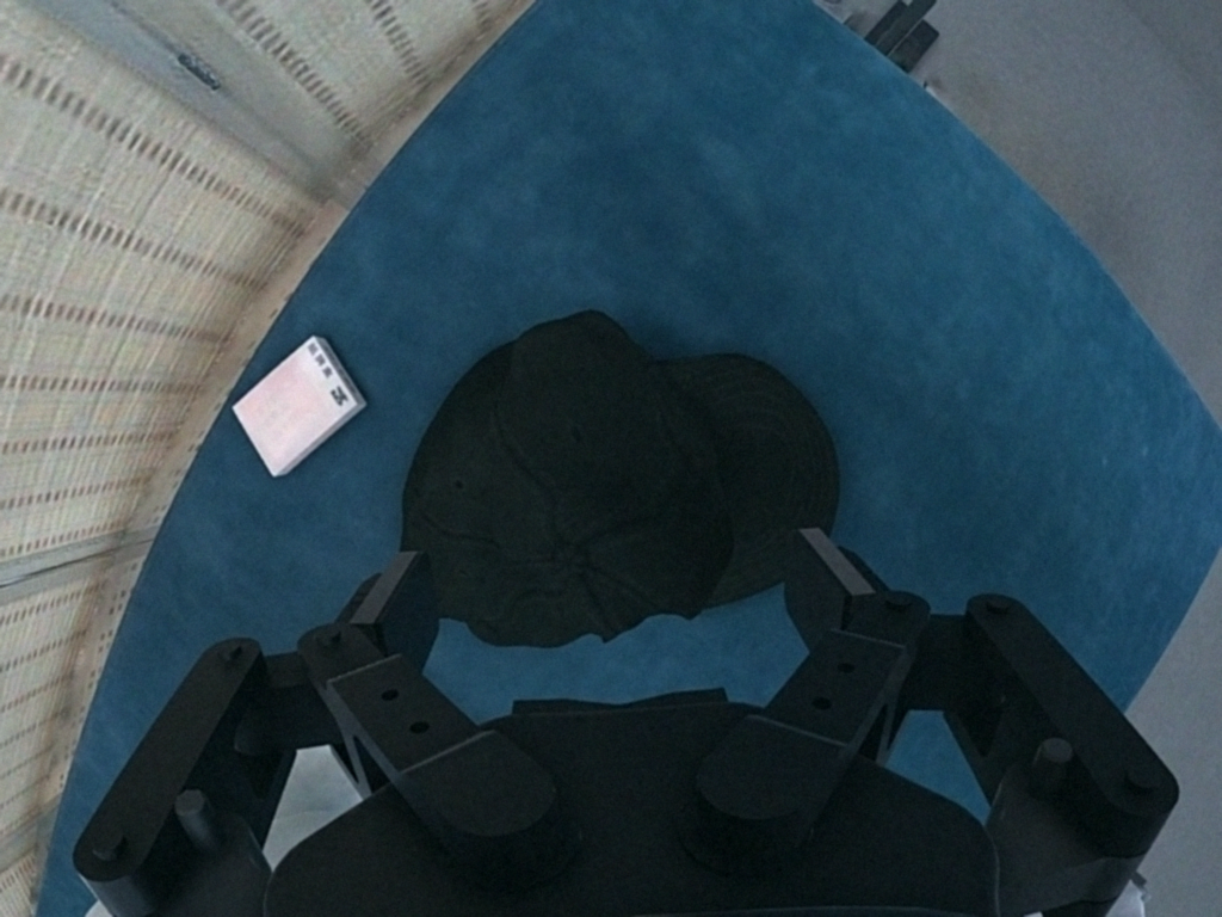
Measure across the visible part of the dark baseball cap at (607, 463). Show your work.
True span ~ 13.1 cm
Edges: (568, 316), (648, 617)
Apparent span = sqrt((648 - 568)**2 + (617 - 316)**2) = 311 px
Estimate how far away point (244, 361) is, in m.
0.582
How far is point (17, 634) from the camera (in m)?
0.454
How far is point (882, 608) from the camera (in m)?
0.102
